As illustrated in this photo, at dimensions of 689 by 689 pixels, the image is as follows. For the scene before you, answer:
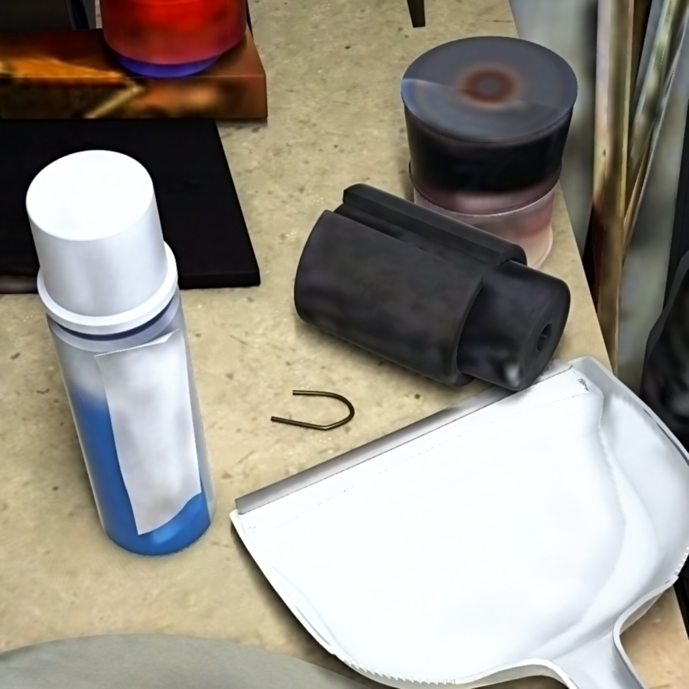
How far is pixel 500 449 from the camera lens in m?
1.056

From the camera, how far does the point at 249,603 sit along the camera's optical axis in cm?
100.3

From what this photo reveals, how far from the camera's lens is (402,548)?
40.12 inches

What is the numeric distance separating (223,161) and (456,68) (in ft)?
0.676

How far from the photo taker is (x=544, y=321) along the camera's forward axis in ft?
3.442

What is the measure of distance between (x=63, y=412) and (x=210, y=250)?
149 mm

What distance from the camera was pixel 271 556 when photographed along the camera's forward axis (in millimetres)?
1013

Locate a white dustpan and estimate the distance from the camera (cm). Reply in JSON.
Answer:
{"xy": [407, 518], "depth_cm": 103.2}

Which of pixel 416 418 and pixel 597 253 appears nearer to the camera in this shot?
pixel 416 418

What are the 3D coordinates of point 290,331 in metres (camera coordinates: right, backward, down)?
(-0.035, -1.135, -0.008)

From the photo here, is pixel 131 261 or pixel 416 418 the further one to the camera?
pixel 416 418

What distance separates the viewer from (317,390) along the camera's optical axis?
3.616ft

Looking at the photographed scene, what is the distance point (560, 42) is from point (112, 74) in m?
0.530

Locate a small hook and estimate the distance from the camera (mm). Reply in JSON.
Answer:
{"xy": [350, 410], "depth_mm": 1086}

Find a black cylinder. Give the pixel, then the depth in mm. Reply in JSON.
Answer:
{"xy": [479, 286], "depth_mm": 1037}

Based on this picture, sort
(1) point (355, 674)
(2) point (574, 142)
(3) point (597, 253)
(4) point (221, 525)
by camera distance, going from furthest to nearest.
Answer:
(2) point (574, 142), (3) point (597, 253), (4) point (221, 525), (1) point (355, 674)

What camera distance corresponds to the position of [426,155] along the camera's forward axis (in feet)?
3.549

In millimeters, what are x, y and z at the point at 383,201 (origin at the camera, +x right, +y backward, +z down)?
(24, -1082, -87)

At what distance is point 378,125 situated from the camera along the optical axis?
1258 millimetres

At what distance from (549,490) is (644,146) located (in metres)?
0.663
